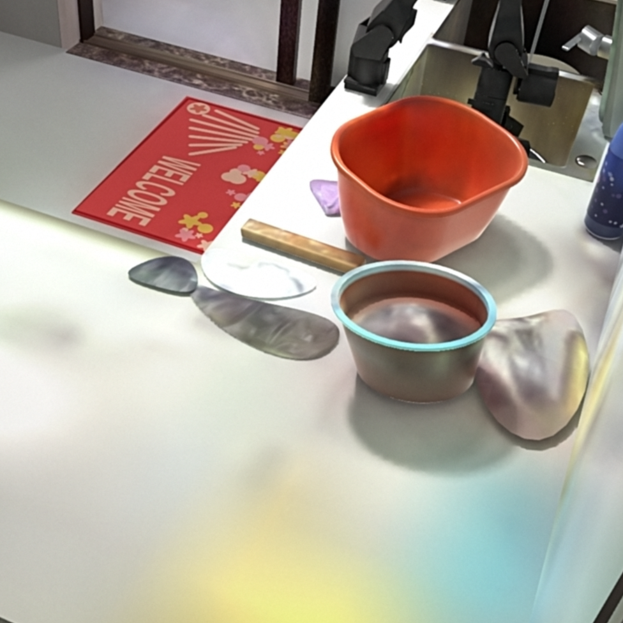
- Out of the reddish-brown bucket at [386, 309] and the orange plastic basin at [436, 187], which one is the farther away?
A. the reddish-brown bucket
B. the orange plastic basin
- B.
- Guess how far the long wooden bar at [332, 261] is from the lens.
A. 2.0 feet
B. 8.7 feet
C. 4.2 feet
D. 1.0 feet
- C.
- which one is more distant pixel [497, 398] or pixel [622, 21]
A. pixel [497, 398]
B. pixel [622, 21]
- B.
